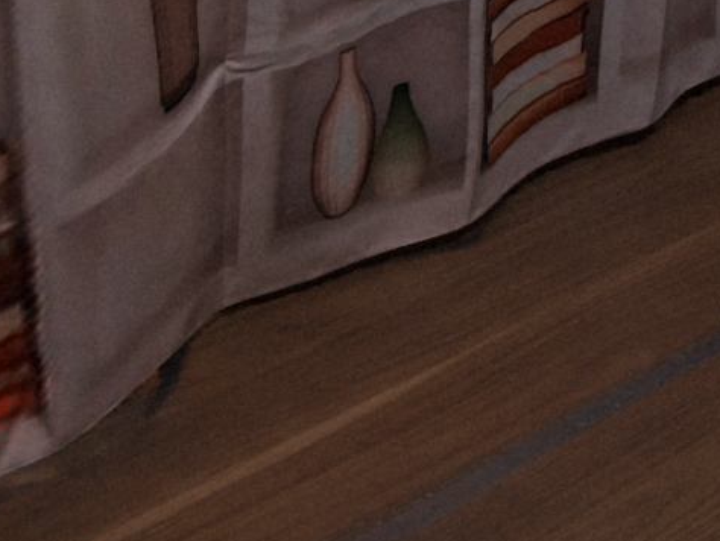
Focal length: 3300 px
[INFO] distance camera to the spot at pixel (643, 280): 2.29 m
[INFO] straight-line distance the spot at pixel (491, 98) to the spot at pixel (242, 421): 0.31 m
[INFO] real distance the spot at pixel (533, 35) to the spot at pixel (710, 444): 0.34 m
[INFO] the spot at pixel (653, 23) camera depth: 2.38 m
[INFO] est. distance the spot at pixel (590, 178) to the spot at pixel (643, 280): 0.13 m
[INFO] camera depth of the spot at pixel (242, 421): 2.10 m
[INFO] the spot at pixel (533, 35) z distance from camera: 2.30 m
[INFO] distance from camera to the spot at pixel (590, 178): 2.39 m
